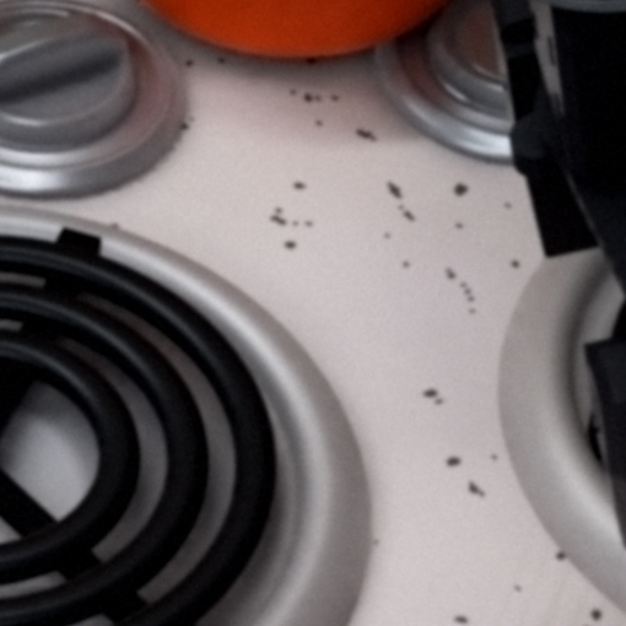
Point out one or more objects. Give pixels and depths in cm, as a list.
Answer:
- knob (25, 138): 71.2 cm

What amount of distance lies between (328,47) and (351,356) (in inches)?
2.95

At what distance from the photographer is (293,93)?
0.74 m

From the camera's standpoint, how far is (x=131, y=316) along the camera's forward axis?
685 mm

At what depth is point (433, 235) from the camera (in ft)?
2.33

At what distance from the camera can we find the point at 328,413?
2.182 feet

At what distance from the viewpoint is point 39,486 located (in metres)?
0.66

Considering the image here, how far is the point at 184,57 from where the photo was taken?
0.74 m

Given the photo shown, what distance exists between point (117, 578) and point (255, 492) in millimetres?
31

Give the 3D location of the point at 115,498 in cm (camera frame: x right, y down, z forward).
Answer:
(-3.3, 3.2, 63.9)

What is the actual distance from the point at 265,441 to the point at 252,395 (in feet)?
0.04

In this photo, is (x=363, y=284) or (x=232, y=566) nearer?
(x=232, y=566)

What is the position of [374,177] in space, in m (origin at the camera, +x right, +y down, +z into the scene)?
(0.012, -0.026, 0.721)

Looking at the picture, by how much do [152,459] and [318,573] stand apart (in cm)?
4.2

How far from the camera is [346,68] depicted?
743 millimetres

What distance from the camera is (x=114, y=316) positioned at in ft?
2.20

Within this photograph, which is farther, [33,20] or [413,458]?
[33,20]

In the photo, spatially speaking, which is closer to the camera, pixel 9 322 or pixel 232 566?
pixel 232 566
